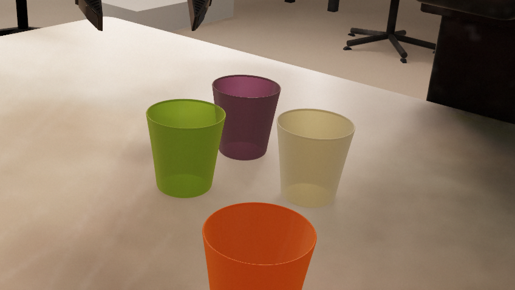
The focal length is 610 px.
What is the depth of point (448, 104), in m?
1.016
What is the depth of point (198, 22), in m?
0.760
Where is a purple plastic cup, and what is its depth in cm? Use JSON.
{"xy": [240, 131], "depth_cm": 69.4}
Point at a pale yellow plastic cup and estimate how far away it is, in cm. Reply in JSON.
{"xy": [313, 145], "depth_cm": 58.6}
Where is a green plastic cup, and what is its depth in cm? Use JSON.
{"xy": [183, 147], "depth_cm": 59.3}
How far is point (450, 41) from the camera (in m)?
0.985
